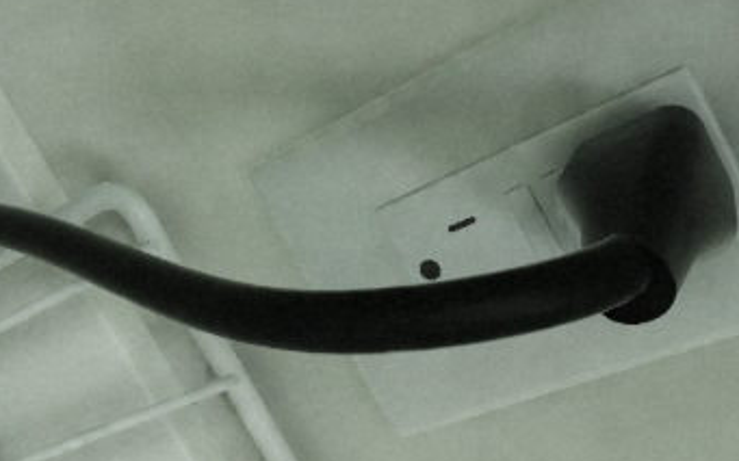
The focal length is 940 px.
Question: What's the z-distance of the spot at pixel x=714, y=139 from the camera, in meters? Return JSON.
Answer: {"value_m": 0.172}

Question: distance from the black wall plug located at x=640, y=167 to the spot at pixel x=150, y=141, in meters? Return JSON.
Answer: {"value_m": 0.115}

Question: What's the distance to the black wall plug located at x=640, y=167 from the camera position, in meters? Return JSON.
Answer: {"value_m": 0.152}

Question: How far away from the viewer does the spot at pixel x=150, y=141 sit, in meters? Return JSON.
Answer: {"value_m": 0.218}

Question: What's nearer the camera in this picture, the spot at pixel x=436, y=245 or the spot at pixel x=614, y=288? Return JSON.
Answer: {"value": "spot at pixel x=614, y=288"}

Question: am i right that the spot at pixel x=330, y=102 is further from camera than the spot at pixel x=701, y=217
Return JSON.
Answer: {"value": true}

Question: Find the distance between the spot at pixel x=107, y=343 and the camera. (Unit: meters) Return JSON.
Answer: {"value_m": 0.229}

